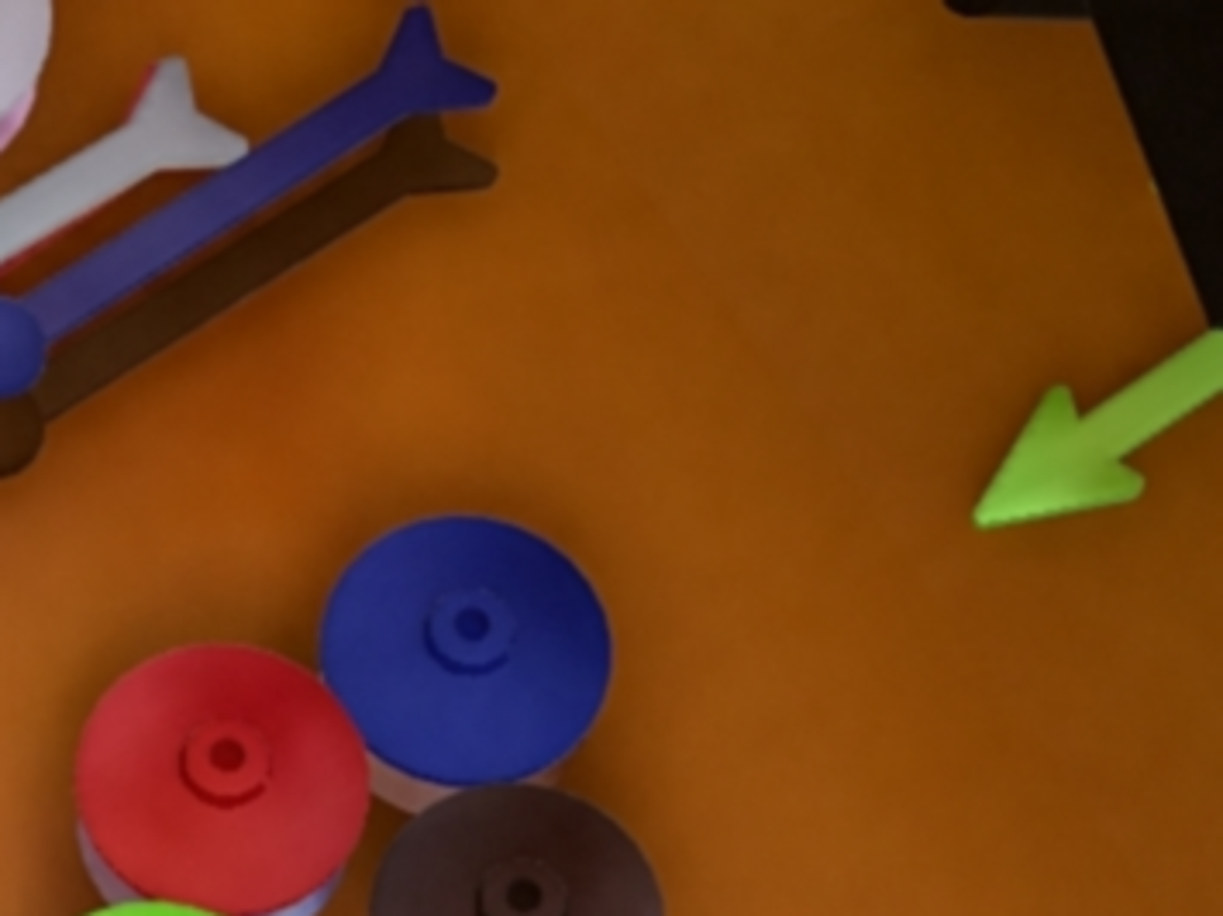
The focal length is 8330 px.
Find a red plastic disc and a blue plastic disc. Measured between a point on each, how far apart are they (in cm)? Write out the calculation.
Red plastic disc: pixel (277, 804), depth ≈ 68.7 cm
Blue plastic disc: pixel (477, 625), depth ≈ 69.3 cm
Gap in the image plane ≈ 2.3 cm
Depth gap = 69.3 - 68.7 = 0.6 cm
Total distance = √(gap in the image plane² + depth gap²) = √(2.3² + 0.6²) = 2.4 cm
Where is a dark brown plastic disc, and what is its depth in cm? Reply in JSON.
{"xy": [494, 869], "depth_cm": 68.3}
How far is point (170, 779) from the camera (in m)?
0.687
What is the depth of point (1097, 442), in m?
0.715
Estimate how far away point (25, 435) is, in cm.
70.8
